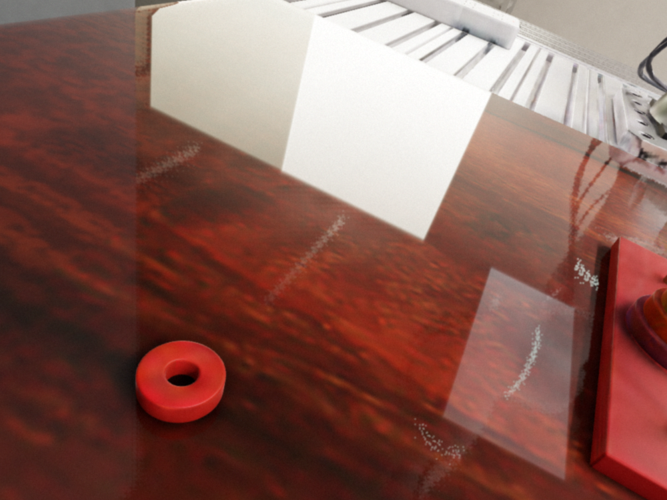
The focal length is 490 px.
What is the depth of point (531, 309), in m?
0.237
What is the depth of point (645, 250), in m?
0.301
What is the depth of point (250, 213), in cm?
22.6
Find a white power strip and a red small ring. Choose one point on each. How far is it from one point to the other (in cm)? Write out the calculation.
White power strip: pixel (476, 15), depth ≈ 65.4 cm
Red small ring: pixel (156, 402), depth ≈ 13.6 cm
Difference across the image ≈ 45.1 cm
Depth difference = 65.4 - 13.6 = 51.8 cm
Total distance = sqrt(difference across the image^2 + depth difference^2) = sqrt(45.1^2 + 51.8^2) = 68.7 cm
